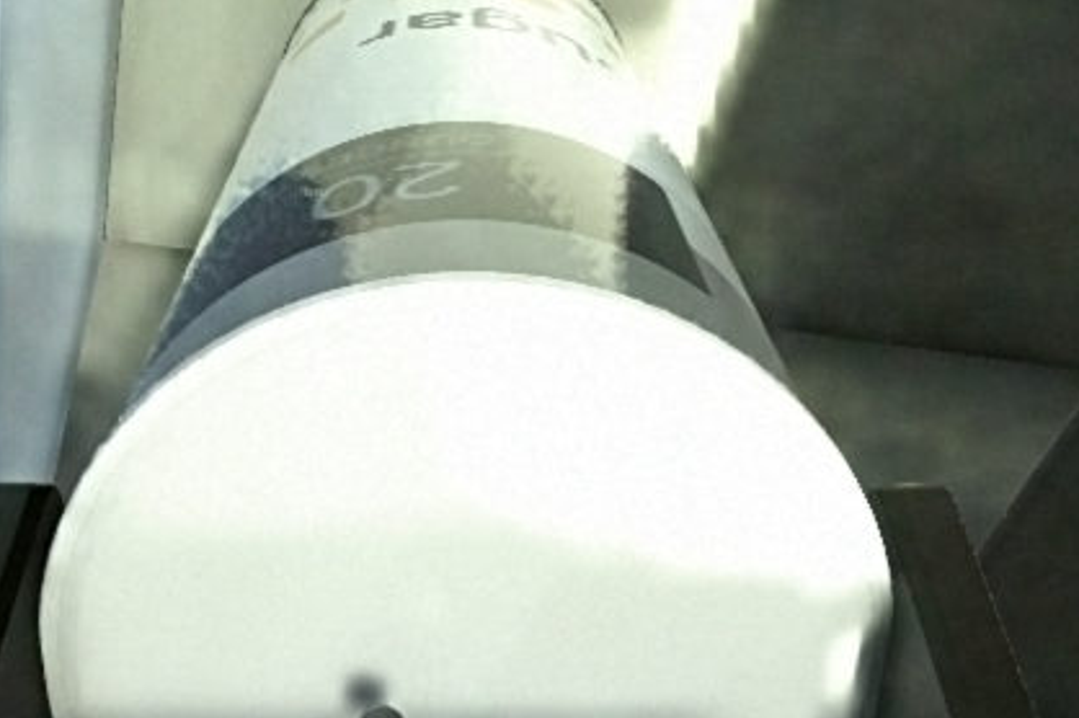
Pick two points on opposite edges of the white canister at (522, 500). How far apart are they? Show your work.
Physical size ≈ 7.1 cm
Opposite edges: (160, 328), (882, 673)
Apparent size = √((882 − 160)² + (673 − 328)²) = 800 px
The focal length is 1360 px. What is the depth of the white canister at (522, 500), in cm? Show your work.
Distance from the camera = focal length × physical size / apparent size = 1360 × 7.1 / 800 = 12.1 cm
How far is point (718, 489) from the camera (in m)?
0.112
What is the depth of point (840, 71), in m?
0.303
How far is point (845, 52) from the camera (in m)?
0.300
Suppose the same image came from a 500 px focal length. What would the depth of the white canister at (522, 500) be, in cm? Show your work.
Distance from the camera = focal length × physical size / apparent size = 500 × 7.1 / 800 = 4.4 cm
